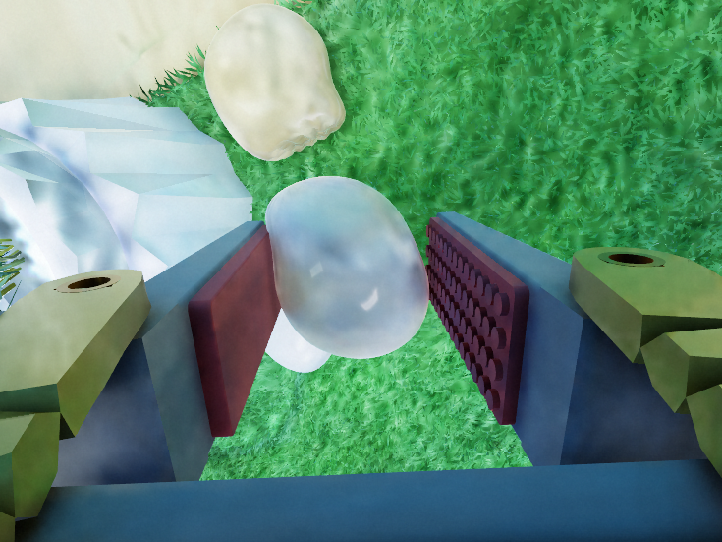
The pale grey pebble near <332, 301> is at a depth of 94 millimetres.
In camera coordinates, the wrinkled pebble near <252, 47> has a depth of 117 millimetres.
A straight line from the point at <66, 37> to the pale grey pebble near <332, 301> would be 157 millimetres long.
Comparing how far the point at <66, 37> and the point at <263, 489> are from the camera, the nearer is the point at <263, 489>.
